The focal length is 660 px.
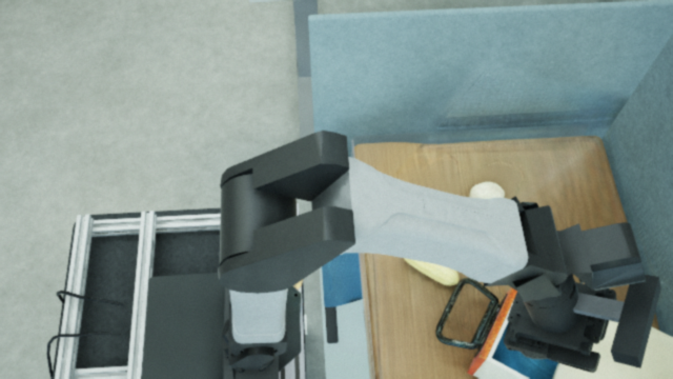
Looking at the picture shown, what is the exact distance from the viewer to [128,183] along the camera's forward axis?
176.3 cm

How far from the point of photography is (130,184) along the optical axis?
69.37 inches

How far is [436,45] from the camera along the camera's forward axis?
1014 mm

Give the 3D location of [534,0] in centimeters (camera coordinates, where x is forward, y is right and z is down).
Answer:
(207.5, 62.7, -59.7)

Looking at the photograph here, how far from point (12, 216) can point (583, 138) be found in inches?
55.91

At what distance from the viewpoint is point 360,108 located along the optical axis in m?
1.073

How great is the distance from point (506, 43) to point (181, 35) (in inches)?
49.39

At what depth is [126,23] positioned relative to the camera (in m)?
2.025

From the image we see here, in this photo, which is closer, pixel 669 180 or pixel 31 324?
pixel 669 180

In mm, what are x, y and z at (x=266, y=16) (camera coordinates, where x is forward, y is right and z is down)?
(2041, -218, -538)

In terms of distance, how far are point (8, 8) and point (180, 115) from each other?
27.70 inches

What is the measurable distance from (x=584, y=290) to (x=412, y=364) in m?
0.263

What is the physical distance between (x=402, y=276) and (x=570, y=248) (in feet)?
1.144

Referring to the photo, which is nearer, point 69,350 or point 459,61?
point 69,350

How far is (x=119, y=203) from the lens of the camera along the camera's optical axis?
5.693 ft

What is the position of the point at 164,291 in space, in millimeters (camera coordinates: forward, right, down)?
(913, -239, 141)

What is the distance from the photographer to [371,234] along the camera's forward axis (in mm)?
483

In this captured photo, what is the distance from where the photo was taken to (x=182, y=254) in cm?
98.4

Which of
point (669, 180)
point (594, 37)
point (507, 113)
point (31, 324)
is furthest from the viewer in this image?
point (31, 324)

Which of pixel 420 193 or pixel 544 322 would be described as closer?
pixel 420 193

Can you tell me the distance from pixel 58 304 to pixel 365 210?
1.353m

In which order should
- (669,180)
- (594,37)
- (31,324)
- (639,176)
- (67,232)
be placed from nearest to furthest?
(669,180) < (639,176) < (594,37) < (31,324) < (67,232)

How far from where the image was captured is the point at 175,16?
203.9cm
